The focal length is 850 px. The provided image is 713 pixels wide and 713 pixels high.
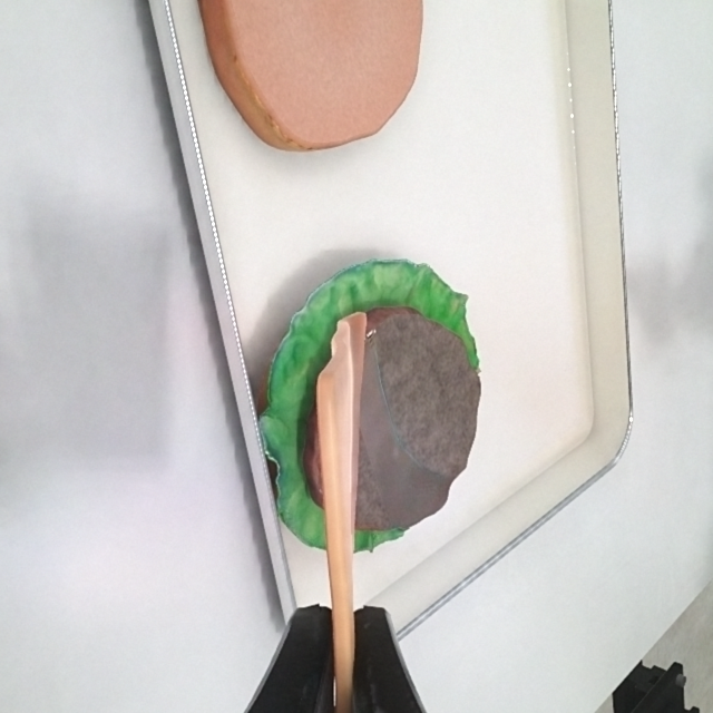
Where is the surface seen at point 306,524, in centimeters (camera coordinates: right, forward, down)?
(-1.8, 31.5, 6.2)

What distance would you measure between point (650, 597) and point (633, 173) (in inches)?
11.51

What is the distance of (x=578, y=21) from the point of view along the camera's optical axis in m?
0.42

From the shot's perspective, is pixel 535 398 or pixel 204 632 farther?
pixel 535 398

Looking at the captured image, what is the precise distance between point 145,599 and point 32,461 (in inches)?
2.73

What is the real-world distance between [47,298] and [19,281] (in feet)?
0.03

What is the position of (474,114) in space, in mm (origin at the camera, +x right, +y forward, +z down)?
(54, 386, -110)

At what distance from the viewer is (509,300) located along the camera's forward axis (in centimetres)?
42.3

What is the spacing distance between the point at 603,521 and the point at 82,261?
377mm

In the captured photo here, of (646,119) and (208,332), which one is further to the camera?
(646,119)

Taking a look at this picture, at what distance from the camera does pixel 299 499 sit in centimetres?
30.8

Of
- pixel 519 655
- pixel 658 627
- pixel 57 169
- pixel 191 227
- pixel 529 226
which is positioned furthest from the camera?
pixel 658 627

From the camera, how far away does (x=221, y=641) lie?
0.33 meters

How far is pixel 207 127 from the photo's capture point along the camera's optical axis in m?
0.29

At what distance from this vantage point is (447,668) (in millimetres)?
432

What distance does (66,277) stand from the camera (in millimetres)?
264

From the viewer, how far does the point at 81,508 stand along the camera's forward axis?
0.28 meters
